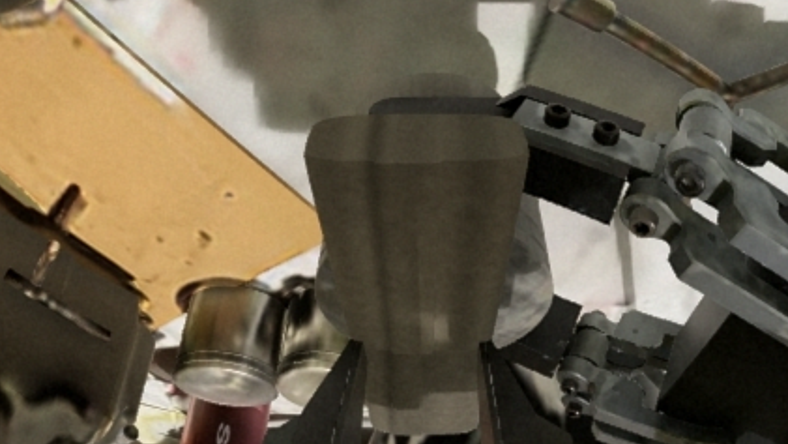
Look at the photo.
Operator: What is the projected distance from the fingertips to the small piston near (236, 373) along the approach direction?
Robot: Approximately 3.5 in
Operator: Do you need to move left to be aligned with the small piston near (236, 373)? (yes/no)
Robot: Yes
